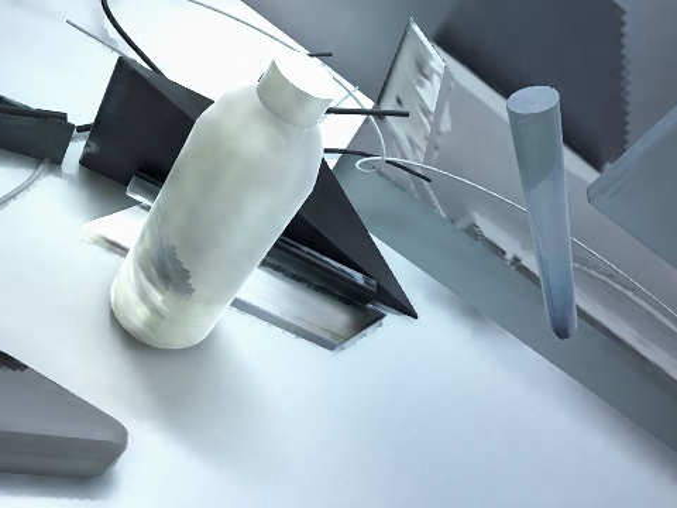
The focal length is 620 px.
How far away from the viewer does the drinking bottle at pixel (181, 281) sit, in cm? Roughly is fine. Say it as you would aloud. thirty-six centimetres
Please report the distance between the lens and the spot at (564, 246). [cm] Roughly is fine. Say it as you would aloud. sixty centimetres
Camera-to-spot at (343, 243) range, in cm? Roughly is fine. Say it as you would aloud. fifty-two centimetres
Estimate how far from the lens the spot at (528, 477) is. [cm] Roughly is fine. Say it as you would aloud. fifty-two centimetres
How far back from the lens is the spot at (270, 453), in cm? Roughly is fine. Say it as you would aloud. forty centimetres
camera to the spot at (110, 124) distance pls
[cm] Roughly is fine. Say it as you would aloud. forty-three centimetres
Out of the spot at (322, 360) and the spot at (202, 462), which is closer in? the spot at (202, 462)
